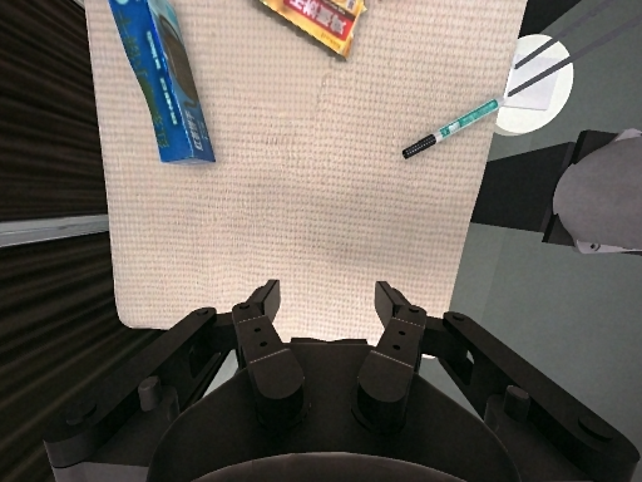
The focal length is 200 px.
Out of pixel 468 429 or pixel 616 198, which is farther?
pixel 616 198

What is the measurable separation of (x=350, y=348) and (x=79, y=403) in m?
0.08

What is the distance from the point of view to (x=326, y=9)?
260mm

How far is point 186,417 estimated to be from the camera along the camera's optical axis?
0.05 metres

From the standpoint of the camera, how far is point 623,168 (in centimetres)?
25.5

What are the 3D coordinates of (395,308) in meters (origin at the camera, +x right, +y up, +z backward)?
(0.041, -0.036, -0.109)

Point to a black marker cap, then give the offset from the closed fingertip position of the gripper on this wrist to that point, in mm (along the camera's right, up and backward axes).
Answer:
[413, 148], offset (130, 172, -145)

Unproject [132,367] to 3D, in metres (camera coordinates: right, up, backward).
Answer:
(-0.061, -0.041, -0.065)

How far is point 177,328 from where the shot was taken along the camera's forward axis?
8.5 centimetres

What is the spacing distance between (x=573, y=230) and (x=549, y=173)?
9.6cm

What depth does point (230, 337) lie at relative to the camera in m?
0.10

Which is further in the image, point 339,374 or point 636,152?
point 636,152

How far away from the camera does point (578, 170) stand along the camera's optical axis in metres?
0.30

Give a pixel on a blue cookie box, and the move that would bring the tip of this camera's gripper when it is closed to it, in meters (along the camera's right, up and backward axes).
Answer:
[157, 67], offset (-0.205, 0.250, -0.097)

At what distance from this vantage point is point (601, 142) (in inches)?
11.63

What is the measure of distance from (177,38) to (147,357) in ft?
1.30

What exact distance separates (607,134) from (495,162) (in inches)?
5.81

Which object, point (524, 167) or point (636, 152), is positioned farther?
point (524, 167)

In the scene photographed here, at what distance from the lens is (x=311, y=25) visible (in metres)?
0.26
